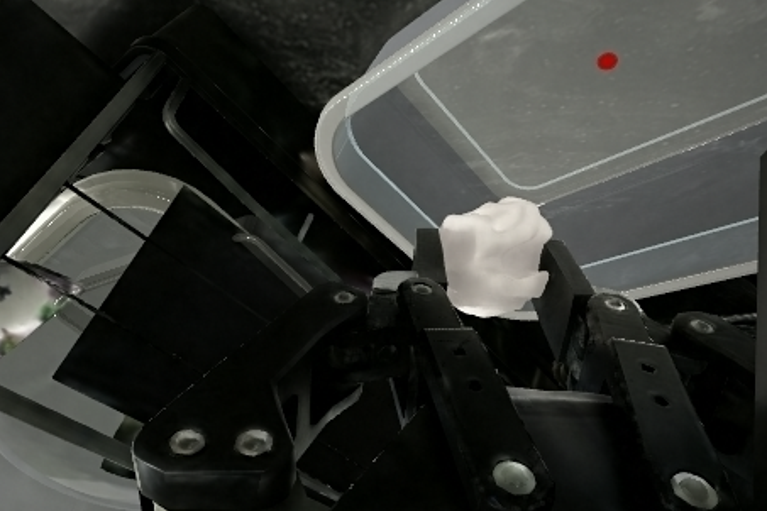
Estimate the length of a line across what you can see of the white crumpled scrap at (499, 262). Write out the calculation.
Real span ≈ 3.3 cm
Edges: (491, 203), (506, 312)
Apparent span = √((506 − 491)² + (312 − 203)²) = 110 px
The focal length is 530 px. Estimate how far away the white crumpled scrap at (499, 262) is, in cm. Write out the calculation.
Depth = focal length × real span / apparent span = 530 × 3.3 / 110 = 15.9 cm
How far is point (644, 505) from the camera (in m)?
0.075
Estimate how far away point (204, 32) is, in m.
0.219
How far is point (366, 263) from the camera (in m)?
0.324
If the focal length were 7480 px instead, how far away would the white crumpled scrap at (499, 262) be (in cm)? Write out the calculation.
Depth = focal length × real span / apparent span = 7480 × 3.3 / 110 = 224.4 cm
